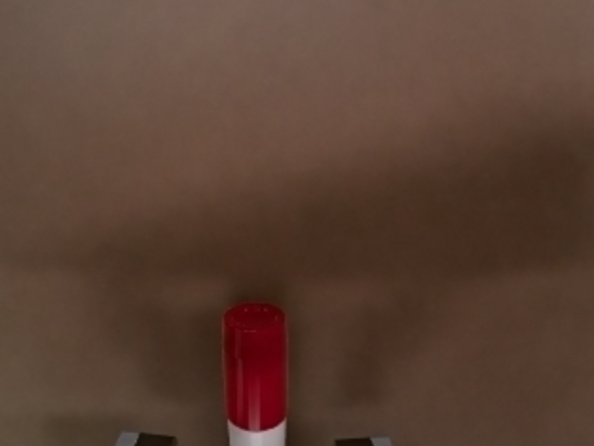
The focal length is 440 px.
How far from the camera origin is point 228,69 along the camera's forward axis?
0.321 ft

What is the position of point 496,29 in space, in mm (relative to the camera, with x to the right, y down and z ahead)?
(52, -48, 97)

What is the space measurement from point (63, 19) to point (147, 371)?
99 millimetres

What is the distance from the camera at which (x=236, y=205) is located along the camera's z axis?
10.6 centimetres

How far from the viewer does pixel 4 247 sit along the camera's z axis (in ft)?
0.352

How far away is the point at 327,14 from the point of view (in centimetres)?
9.5

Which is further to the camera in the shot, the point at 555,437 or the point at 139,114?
the point at 555,437

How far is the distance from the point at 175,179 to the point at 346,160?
4.2cm

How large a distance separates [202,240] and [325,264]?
3.2 centimetres

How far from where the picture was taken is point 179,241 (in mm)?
108

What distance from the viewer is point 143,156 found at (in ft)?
0.336

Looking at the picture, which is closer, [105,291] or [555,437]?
[105,291]

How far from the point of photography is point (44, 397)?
0.396 feet

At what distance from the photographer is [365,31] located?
9.6 centimetres

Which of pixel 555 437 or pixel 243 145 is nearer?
pixel 243 145

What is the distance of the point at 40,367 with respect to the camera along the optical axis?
0.118 m

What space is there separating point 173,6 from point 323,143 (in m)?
0.049

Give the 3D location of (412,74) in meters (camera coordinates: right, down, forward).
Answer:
(0.028, -0.035, 0.100)

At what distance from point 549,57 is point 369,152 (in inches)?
2.27

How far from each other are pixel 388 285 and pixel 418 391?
0.125 feet

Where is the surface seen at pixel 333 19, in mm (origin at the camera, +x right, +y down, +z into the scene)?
(9, -48, 96)
